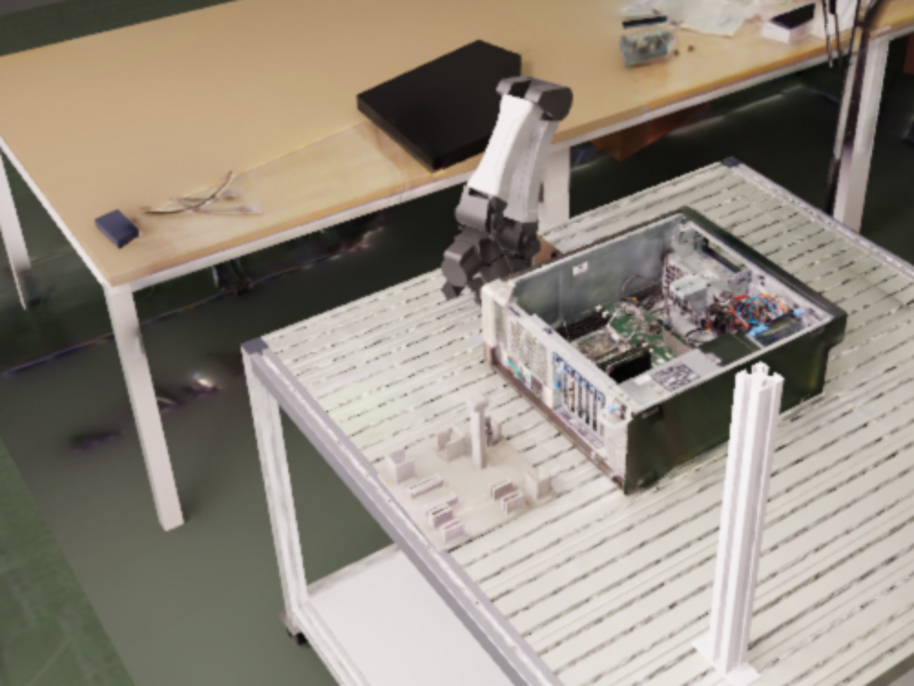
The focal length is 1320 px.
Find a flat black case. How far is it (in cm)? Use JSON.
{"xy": [438, 106], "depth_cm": 326.6}
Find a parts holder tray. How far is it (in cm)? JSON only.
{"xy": [427, 488], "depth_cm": 210.5}
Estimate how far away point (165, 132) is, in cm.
325.3
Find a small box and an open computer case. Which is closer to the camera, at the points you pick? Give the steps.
Small box: at (641, 41), depth ~ 361.2 cm
Open computer case: at (655, 396), depth ~ 205.0 cm
Comparison: 205.0 < 361.2
Answer: open computer case
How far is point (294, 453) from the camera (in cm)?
342.7
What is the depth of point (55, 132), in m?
3.256
